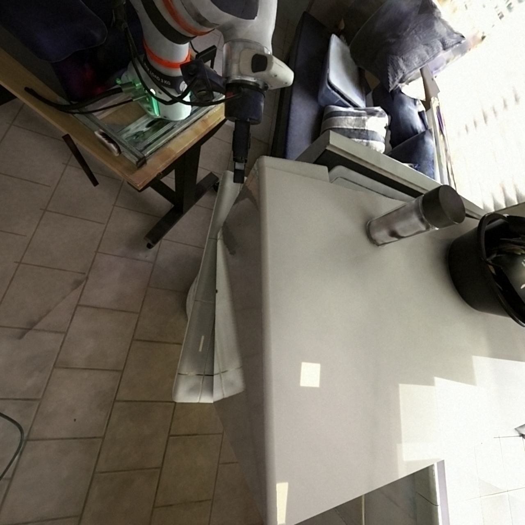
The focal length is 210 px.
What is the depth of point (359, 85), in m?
1.487
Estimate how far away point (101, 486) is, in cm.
102.1
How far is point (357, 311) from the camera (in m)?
0.258
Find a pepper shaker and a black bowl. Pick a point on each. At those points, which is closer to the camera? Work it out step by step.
Pepper shaker: pixel (400, 220), depth ≈ 24.8 cm
Black bowl: pixel (490, 226), depth ≈ 35.4 cm
Comparison: 24.8 < 35.4
Closer to the camera: pepper shaker
